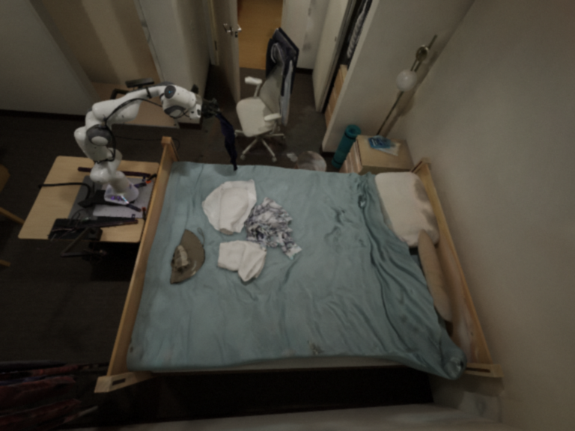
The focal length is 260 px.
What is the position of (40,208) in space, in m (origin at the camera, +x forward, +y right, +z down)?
(1.803, -1.745, -0.050)

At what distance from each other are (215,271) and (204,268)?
0.234 ft

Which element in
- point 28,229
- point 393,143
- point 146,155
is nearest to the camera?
point 28,229

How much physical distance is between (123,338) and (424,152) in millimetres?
2667

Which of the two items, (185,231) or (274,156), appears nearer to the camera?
(185,231)

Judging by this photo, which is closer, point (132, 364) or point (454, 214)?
point (132, 364)

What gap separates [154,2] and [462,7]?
7.814 ft

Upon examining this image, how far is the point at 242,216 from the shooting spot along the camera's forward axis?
188.8 centimetres

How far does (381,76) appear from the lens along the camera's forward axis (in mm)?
2360

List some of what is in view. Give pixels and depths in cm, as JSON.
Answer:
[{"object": "hat", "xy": [184, 259], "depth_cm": 166.7}, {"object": "clothes rack", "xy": [16, 390], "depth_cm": 116.1}, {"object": "jacket", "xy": [285, 42], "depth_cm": 227.2}, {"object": "office chair", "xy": [255, 120], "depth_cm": 288.1}, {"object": "white cloth", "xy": [230, 204], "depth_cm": 186.5}, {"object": "white ball", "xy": [402, 82], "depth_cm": 210.7}]

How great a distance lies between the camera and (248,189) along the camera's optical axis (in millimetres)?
2005

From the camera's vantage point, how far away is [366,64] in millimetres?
2254

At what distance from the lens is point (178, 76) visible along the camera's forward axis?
2.639 metres

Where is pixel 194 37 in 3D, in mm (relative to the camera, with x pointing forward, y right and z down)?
(2833, -1033, -1978)

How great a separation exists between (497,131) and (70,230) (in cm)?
287.5

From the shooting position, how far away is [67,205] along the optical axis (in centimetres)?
184.1

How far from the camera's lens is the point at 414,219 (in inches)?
76.87

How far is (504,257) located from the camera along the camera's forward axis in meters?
1.583
